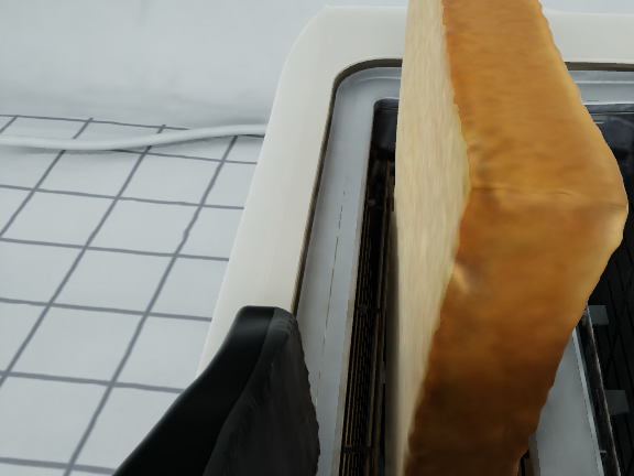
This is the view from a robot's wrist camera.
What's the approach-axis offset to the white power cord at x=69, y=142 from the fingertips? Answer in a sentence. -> Ignoring sideways offset, the white power cord at x=69, y=142 is ahead of the fingertips along the gripper's pointing direction by 30.6 cm.
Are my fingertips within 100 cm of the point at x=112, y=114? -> yes
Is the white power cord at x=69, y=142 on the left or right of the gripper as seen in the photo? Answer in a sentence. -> The lateral correction needed for the white power cord at x=69, y=142 is to the left.
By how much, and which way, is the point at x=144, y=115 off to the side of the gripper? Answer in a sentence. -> Seen from the wrist camera, the point at x=144, y=115 is offset from the fingertips by 18.2 cm to the left.
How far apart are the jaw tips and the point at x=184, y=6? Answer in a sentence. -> The point at x=184, y=6 sits 37.4 cm from the gripper's fingertips.
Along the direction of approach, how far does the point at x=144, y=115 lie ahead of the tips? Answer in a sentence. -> Along the tool axis, the point at x=144, y=115 sits beyond the tool tip by 35.7 cm.
